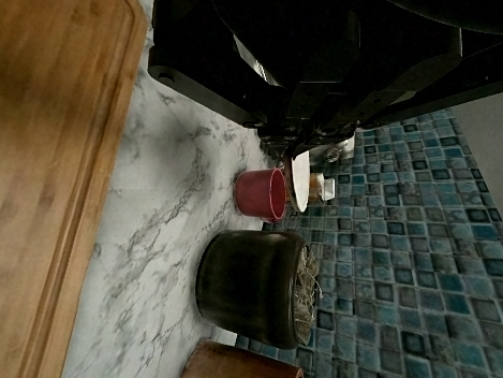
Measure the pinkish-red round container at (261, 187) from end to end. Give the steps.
Real span: about 10.1 cm
Edge pixels: (260, 169), (260, 219)
Span in pixels = 219 - 169 = 50 px
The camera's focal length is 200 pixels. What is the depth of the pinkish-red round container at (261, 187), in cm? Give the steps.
Depth = focal length * real span / span in pixels = 200 * 10.1 / 50 = 40.4 cm
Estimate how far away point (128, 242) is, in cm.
20.9
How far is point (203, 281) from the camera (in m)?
0.289
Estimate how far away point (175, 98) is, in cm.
26.9
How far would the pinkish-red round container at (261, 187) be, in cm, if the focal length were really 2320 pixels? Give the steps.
Depth = focal length * real span / span in pixels = 2320 * 10.1 / 50 = 468.6 cm
